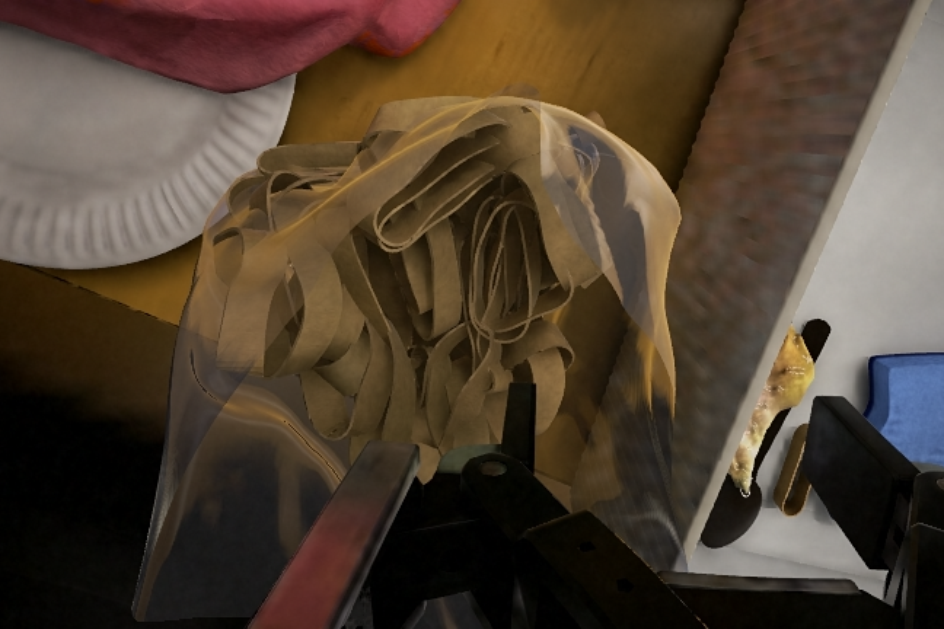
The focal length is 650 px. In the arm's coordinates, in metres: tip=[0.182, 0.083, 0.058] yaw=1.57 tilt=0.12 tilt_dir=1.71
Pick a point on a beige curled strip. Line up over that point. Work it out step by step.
Beige curled strip: pixel (542, 302)
Going straight down, the gripper lands at: (649, 384)
Offset right in the image ≈ -0.027 m
Offset up in the image ≈ 0.012 m
Image right, in the arm's axes = (cos(yaw), sin(yaw)) = (cos(1.57), sin(1.57)) = (0.001, 1.000)
Image up, in the arm's axes = (-sin(yaw), cos(yaw)) = (-1.000, 0.001)
Move = offset right · image right + offset up · image up = -0.027 · (0.001, 1.000) + 0.012 · (-1.000, 0.001) = (-0.012, -0.027) m
Goal = tip + move = (0.182, 0.083) + (-0.012, -0.027) = (0.170, 0.056) m
Length of the move = √((-0.012)² + (-0.027)²) = 0.030 m
Lined up before the move (within 0.02 m)? 0.030 ≥ 0.02, so no
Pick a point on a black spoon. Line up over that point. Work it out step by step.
Black spoon: pixel (743, 514)
Going straight down, the gripper lands at: (649, 384)
Offset right in the image ≈ 0.109 m
Offset up in the image ≈ -0.148 m
Image right, in the arm's axes = (cos(yaw), sin(yaw)) = (cos(1.57), sin(1.57)) = (0.001, 1.000)
Image up, in the arm's axes = (-sin(yaw), cos(yaw)) = (-1.000, 0.001)
Move = offset right · image right + offset up · image up = 0.109 · (0.001, 1.000) + (-0.148) · (-1.000, 0.001) = (0.148, 0.109) m
Goal = tip + move = (0.182, 0.083) + (0.148, 0.109) = (0.330, 0.192) m
Length of the move = √(0.148² + 0.109²) = 0.184 m
Lined up before the move (within 0.02 m)? 0.184 ≥ 0.02, so no
